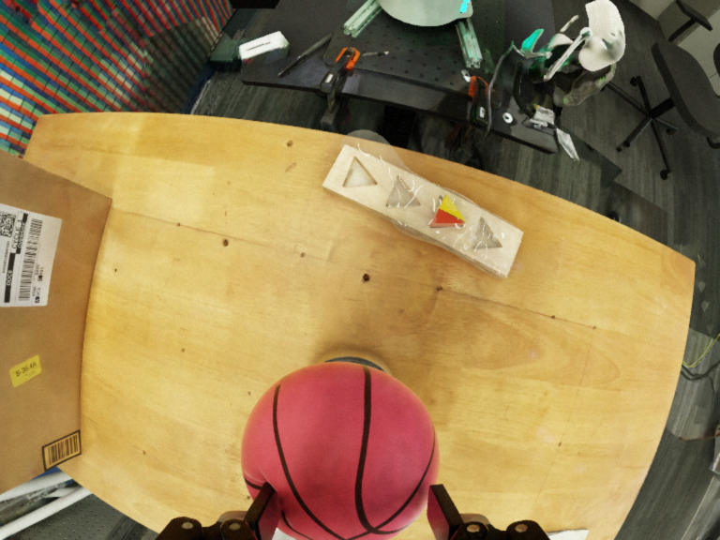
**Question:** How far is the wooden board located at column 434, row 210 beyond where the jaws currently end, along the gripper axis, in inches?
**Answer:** 6.0 in

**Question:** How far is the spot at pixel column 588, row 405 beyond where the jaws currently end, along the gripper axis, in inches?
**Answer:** 7.1 in

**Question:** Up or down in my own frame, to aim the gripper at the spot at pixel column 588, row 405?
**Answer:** down

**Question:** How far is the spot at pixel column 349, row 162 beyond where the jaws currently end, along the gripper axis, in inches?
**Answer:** 6.5 in

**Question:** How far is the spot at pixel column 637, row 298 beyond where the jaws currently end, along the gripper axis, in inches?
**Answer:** 7.0 in

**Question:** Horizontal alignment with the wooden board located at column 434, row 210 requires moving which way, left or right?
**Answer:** right

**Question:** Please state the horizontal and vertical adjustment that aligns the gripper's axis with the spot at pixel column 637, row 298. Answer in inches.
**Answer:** right: 14.8 in, then up: 3.6 in

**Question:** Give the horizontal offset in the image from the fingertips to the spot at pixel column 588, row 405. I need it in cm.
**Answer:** right: 29.1 cm

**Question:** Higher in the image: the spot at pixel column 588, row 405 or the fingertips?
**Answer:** the spot at pixel column 588, row 405

